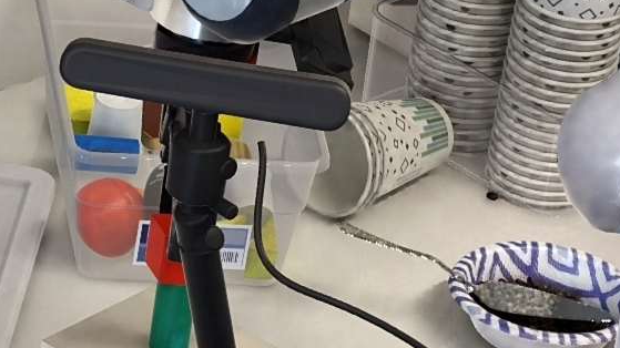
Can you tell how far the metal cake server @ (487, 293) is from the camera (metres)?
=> Roughly 3.58 meters from the viewpoint.
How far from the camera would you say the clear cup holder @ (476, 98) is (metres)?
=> It's about 3.78 meters away.
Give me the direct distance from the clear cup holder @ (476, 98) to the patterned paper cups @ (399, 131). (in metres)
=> ~0.09 meters
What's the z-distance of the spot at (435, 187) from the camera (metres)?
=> Somewhere near 3.79 meters.
